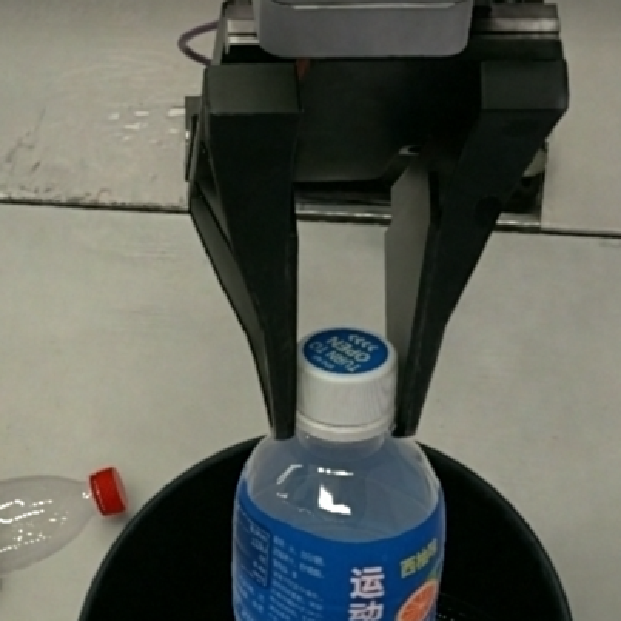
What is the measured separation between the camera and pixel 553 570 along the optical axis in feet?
1.706

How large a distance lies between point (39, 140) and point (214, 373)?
28.5 cm

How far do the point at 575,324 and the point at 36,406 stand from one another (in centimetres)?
39.6

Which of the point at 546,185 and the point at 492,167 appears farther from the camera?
the point at 546,185

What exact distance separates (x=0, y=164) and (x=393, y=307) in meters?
0.740

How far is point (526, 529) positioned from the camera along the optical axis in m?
0.531

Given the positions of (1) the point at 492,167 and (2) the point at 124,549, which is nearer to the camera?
(1) the point at 492,167

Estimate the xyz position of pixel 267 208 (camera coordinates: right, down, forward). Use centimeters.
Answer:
(-1.1, -2.6, 31.7)

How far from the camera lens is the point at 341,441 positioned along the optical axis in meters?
0.355

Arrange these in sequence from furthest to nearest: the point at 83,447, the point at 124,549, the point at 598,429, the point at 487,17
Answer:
1. the point at 83,447
2. the point at 598,429
3. the point at 124,549
4. the point at 487,17

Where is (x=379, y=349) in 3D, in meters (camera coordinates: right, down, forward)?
(0.020, 0.011, 0.359)

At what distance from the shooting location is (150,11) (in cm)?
110.3

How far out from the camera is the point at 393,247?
37.2cm

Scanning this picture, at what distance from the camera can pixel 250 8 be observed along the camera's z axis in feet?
0.967

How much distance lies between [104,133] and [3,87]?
11.6cm

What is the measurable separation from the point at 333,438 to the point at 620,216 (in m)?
0.607

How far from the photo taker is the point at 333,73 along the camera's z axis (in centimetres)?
29.5

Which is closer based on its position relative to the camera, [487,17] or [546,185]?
[487,17]

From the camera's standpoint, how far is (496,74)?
0.294 meters

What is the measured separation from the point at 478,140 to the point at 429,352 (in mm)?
70

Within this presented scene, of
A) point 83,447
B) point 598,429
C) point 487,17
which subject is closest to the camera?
point 487,17

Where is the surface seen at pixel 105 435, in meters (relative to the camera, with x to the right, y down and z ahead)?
(-0.149, 0.090, 0.895)

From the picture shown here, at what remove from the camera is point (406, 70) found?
296mm
